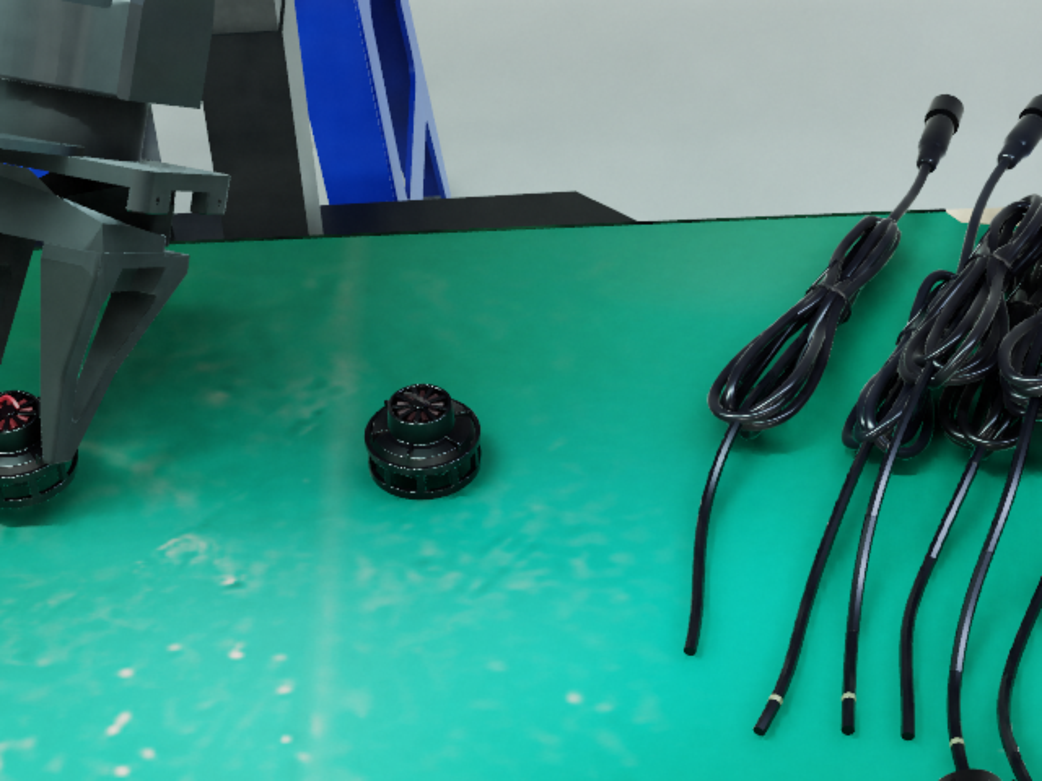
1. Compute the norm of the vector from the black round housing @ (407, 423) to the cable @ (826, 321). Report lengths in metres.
0.156m
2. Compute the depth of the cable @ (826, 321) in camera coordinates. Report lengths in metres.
0.788m
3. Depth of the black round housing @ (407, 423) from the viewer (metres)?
0.739m
